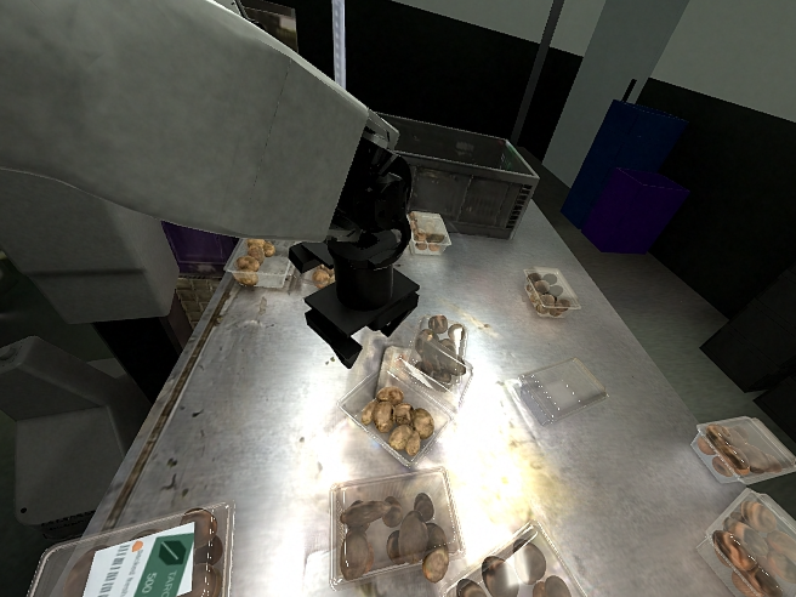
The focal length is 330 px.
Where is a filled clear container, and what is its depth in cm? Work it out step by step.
Location: (365, 524)
Opposite edges: (329, 532), (459, 522)
Size in the image = √((459 - 329)² + (532 - 522)²) = 130 px
True size ≈ 16.1 cm
Depth = focal length × true size / size in the image = 330 × 16.1 / 130 = 40.9 cm
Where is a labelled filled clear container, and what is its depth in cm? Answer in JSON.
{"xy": [169, 573], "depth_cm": 32.6}
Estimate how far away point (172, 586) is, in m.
0.32
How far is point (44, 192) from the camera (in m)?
0.46
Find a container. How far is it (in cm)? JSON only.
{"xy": [716, 442], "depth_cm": 62.2}
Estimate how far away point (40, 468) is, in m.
0.76
